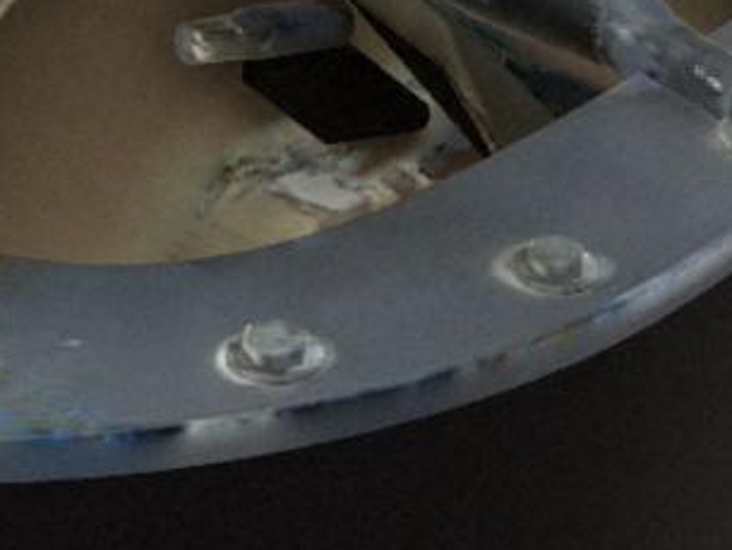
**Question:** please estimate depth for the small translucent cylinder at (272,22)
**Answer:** around 730 millimetres

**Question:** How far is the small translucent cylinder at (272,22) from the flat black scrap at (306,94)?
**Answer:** around 23 millimetres

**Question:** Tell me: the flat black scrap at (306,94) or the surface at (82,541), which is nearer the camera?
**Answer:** the surface at (82,541)

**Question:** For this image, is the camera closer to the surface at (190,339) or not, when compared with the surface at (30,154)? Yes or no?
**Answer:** yes

